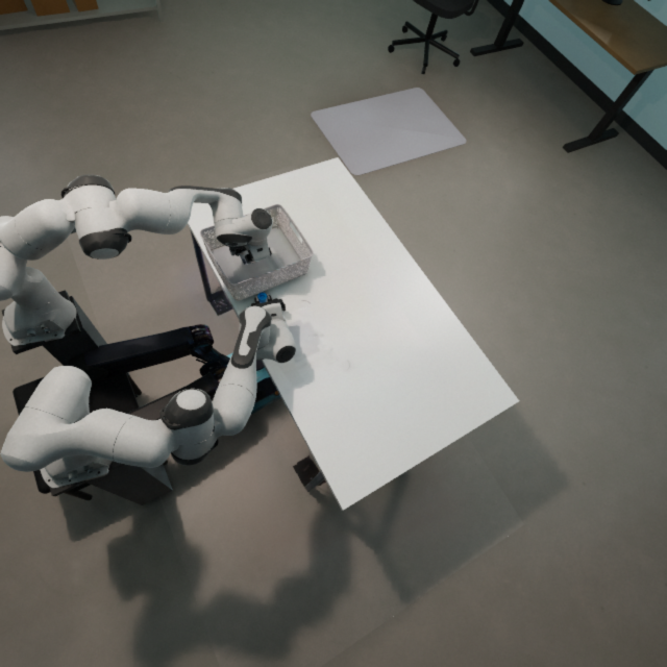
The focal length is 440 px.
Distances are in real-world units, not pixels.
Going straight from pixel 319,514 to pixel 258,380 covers 0.72 m.
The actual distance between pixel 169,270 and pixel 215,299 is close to 0.33 m.
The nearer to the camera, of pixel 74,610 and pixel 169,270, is pixel 74,610.
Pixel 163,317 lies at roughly 2.40 m from the camera.
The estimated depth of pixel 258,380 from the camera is 2.28 m.
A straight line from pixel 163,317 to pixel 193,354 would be 0.71 m long.
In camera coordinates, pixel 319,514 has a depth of 2.06 m.
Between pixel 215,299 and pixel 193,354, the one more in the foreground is pixel 193,354.
